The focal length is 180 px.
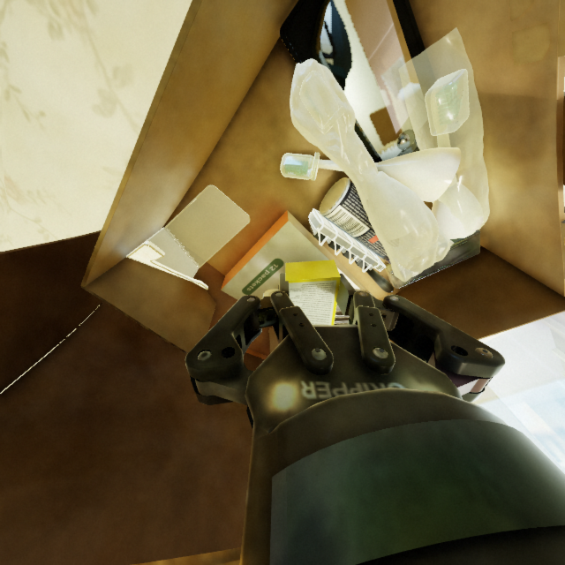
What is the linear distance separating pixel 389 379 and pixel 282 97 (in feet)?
0.623

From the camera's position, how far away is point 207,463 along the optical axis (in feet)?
0.473

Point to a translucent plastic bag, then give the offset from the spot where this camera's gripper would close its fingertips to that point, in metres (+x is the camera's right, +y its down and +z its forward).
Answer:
(405, 214), offset (0.059, -0.046, -0.047)

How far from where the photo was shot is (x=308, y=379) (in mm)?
71

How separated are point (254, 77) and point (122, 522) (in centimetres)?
28.4

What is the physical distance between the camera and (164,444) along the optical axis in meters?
0.138

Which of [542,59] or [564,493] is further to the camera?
[542,59]

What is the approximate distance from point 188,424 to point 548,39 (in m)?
0.293

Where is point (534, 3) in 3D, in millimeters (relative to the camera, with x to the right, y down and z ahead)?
(91, -101, 67)

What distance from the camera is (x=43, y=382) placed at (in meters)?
0.127

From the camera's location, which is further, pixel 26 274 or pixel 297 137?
pixel 297 137

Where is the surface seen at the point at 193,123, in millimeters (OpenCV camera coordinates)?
(-48, -87, 100)

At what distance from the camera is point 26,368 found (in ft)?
0.410

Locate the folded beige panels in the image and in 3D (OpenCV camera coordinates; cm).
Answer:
[199,217], at (-8.4, -6.5, 18.4)

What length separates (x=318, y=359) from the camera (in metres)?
0.072

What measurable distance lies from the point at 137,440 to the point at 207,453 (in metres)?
0.054

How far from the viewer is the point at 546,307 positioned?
0.517ft

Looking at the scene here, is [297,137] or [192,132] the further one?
[297,137]

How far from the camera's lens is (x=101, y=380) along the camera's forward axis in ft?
0.484
